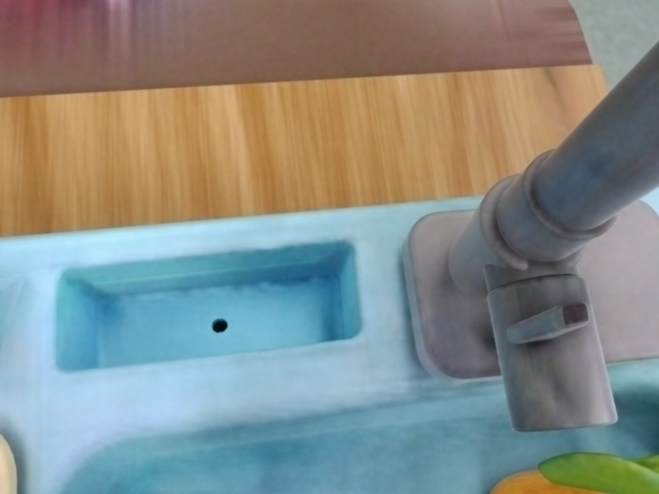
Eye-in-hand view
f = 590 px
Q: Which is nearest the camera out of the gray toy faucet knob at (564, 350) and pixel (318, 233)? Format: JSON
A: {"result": "gray toy faucet knob at (564, 350)"}
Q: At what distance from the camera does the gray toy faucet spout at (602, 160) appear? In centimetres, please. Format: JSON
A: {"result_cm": 10.3}
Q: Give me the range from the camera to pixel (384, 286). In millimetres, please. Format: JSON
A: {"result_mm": 191}
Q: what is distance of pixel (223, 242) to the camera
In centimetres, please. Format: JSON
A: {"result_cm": 19.2}
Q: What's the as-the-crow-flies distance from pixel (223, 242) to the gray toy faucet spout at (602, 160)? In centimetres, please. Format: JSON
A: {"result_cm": 12.2}
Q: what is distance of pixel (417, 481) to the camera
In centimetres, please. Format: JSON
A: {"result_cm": 22.5}
